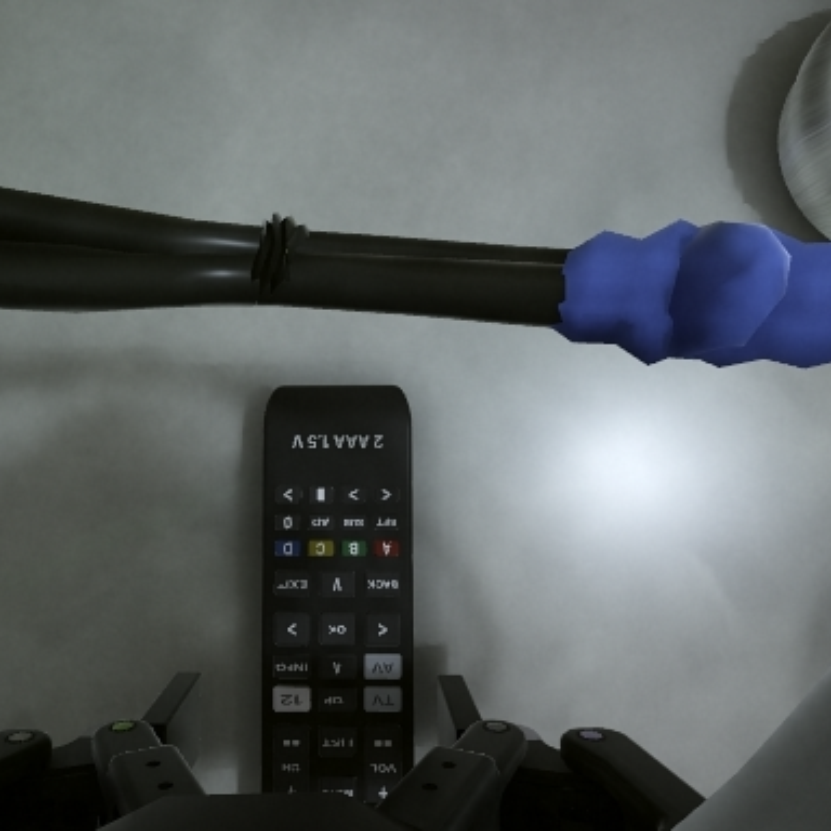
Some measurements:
(1) Determine if the end effector, advanced 3 cm along its pointing direction, would still be short of point 483,109.
Solution: no
(2) In the end effector's frame, what is the left/right and up/down move toward point 572,518 in cm? Round it.
Solution: 8 right, 5 up
(3) Tell me the up/down offset of point 483,109 relative to the end effector's line of sight in the wrist image. Measure in cm. Round it.
Solution: 18 up
(4) Is point 483,109 found on the right side of the jaws from the camera's view?
Solution: yes
